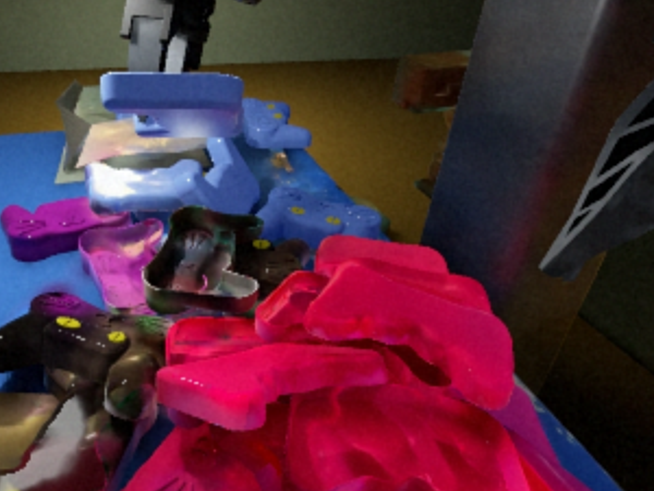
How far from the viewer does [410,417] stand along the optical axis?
0.34 meters

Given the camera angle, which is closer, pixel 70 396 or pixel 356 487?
pixel 356 487

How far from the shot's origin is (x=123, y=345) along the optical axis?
34.5 cm

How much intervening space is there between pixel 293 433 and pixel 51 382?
17.0cm

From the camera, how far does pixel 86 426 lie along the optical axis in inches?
12.43

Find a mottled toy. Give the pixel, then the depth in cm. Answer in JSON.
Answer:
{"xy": [210, 241], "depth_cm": 47.3}

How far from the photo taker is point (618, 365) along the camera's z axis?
123.3cm

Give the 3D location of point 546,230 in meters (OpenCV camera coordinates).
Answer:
(0.157, -0.016, 0.474)

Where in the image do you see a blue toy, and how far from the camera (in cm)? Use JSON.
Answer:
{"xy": [221, 105], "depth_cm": 30.3}

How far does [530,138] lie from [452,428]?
0.23m

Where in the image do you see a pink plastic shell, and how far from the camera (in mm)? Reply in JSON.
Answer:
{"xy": [461, 450], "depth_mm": 326}

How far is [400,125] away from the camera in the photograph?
2149 millimetres

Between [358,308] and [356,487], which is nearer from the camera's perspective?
[356,487]

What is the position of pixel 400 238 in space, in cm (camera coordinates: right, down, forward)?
(15.3, -2.7, 148.7)

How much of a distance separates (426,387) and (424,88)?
716 mm

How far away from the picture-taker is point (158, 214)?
53.1 cm

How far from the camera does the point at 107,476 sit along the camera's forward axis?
11.72 inches

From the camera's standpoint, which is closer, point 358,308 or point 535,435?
point 358,308

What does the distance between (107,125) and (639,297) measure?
0.80 metres

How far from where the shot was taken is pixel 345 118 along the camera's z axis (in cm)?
214.3
